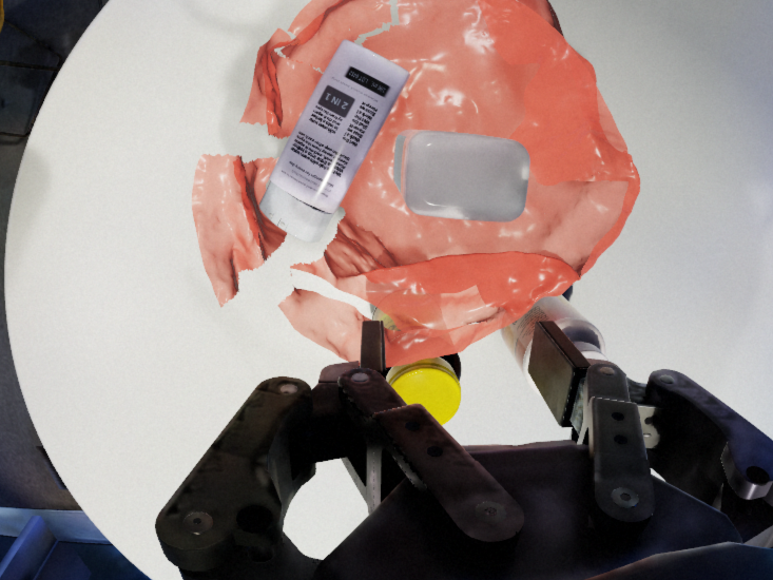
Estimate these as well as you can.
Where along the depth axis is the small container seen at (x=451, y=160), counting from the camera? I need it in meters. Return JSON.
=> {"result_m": 0.202}
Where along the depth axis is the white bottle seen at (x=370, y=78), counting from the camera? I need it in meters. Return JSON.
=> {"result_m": 0.243}
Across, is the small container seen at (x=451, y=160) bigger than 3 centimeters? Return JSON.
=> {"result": true}
